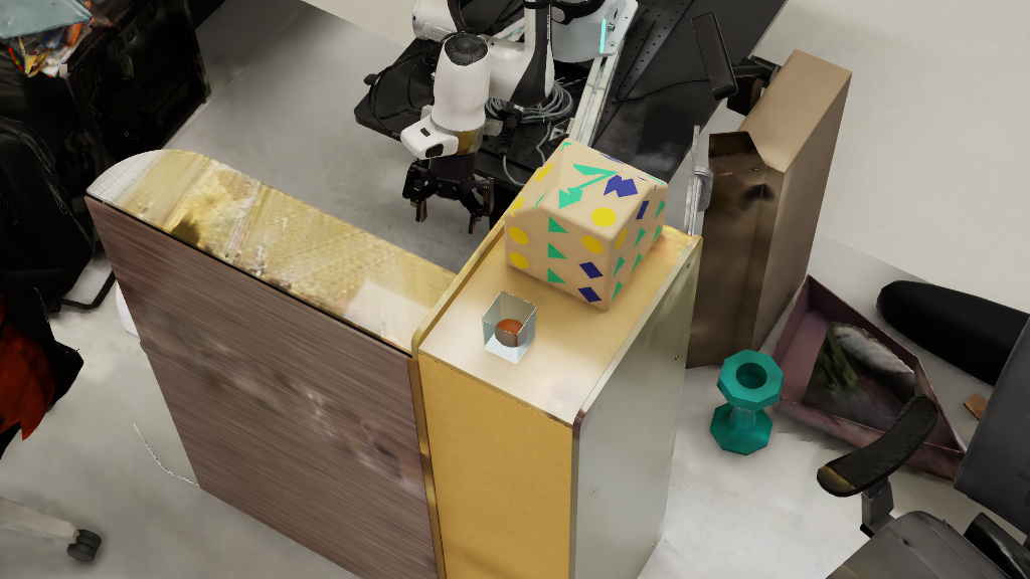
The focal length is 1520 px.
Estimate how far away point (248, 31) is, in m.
4.007
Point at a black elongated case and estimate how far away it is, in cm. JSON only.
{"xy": [923, 307], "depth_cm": 329.6}
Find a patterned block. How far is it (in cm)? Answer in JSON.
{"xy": [582, 198], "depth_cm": 213.1}
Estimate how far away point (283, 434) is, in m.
2.725
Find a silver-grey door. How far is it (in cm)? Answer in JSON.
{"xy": [694, 201], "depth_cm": 241.3}
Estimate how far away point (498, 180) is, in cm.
278.6
